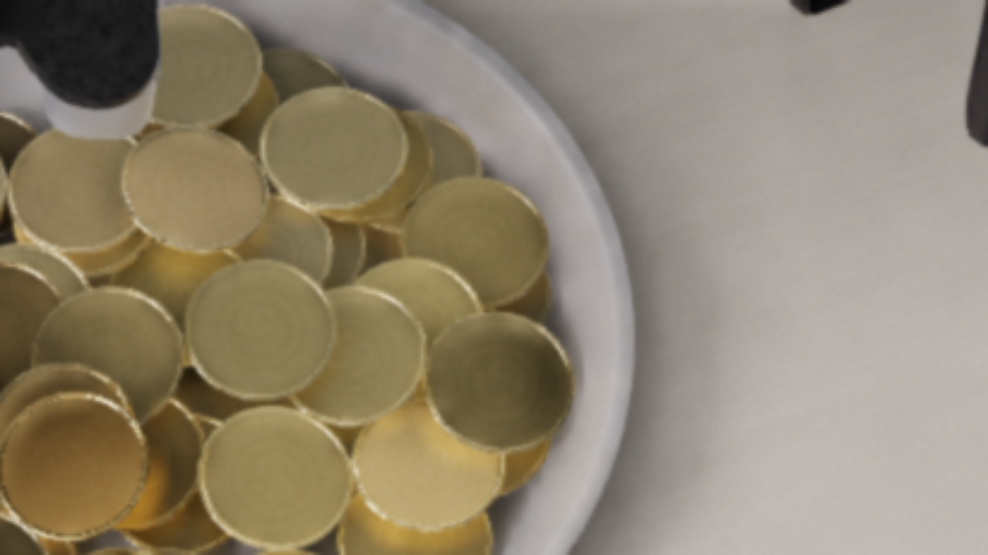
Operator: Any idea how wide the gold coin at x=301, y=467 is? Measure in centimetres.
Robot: About 3.3 cm
